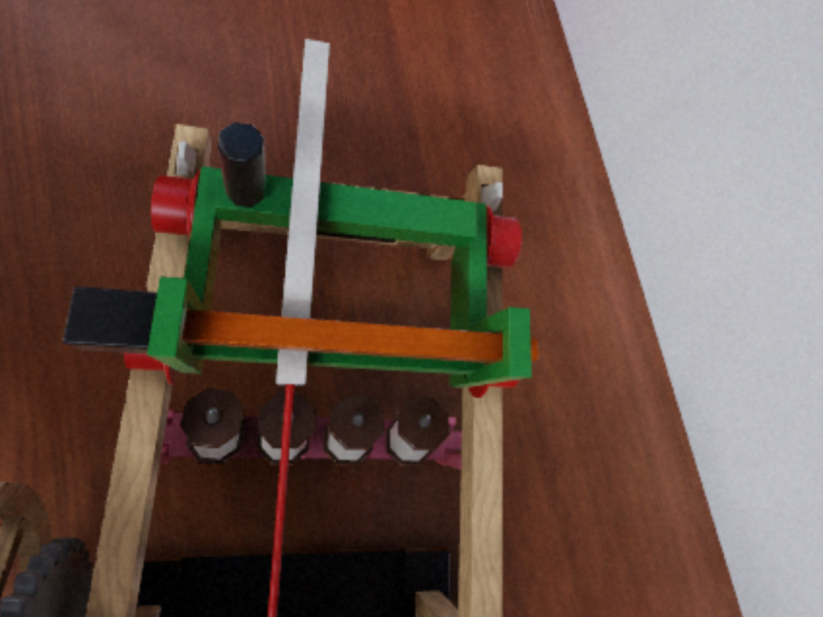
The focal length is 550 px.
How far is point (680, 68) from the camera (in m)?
0.35
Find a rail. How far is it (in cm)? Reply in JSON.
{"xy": [154, 400], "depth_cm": 21.9}
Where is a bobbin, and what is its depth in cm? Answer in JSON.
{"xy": [210, 439], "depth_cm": 23.5}
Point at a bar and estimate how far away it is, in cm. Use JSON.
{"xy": [264, 328], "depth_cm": 18.3}
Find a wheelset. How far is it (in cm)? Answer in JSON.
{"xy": [165, 212], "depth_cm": 21.8}
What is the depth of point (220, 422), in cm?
23.9
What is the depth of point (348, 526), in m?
0.32
